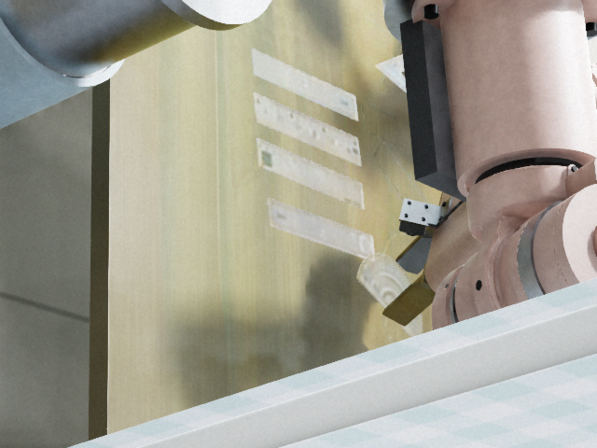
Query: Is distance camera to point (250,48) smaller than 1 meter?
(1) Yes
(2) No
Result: (2)
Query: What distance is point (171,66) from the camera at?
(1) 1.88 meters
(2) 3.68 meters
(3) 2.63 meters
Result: (1)
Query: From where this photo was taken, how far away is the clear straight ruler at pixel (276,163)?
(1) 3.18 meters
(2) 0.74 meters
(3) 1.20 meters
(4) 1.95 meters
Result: (4)
